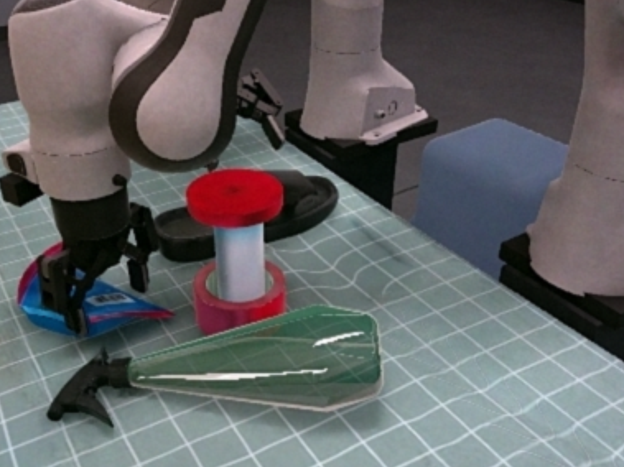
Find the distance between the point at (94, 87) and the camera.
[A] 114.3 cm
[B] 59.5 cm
B

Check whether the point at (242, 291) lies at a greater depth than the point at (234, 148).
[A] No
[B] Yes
A

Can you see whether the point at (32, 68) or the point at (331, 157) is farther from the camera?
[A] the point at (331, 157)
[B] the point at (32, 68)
A

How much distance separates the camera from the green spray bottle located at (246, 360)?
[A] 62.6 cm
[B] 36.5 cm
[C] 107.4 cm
A

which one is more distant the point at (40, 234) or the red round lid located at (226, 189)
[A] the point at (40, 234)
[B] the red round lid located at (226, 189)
A

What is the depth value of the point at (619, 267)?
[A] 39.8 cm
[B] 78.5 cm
B

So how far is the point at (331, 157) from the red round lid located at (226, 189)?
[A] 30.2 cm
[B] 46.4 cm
B

